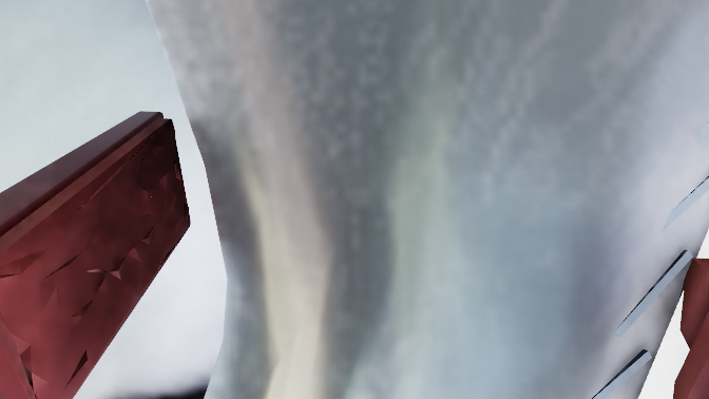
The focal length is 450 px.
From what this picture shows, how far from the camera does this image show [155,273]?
0.235 ft

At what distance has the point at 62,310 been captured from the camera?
0.050m

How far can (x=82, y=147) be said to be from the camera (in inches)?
2.44

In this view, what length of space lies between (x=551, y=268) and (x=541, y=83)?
16 millimetres

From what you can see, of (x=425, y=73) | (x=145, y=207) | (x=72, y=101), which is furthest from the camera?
(x=72, y=101)

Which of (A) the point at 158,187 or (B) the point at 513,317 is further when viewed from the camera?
(A) the point at 158,187

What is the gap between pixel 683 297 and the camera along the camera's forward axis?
4.4 centimetres

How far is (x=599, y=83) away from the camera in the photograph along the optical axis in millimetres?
36

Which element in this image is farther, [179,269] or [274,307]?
[179,269]

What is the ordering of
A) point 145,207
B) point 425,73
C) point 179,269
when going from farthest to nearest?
1. point 179,269
2. point 145,207
3. point 425,73

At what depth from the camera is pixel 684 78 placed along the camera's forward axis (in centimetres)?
3.7

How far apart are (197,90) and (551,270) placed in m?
0.037

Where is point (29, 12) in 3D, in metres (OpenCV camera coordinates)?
(-0.087, -0.050, 0.122)

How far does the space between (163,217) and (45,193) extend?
2.3 cm

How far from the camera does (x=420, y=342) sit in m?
0.040

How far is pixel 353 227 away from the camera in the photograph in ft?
0.129

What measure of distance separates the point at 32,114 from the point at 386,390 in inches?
5.93

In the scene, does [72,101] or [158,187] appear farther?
[72,101]

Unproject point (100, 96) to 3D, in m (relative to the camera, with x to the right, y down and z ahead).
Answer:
(-0.078, -0.032, 0.141)

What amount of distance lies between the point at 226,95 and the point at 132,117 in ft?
0.133

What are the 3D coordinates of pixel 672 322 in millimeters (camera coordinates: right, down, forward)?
(32, 12, 45)

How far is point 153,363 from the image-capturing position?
9.69 inches
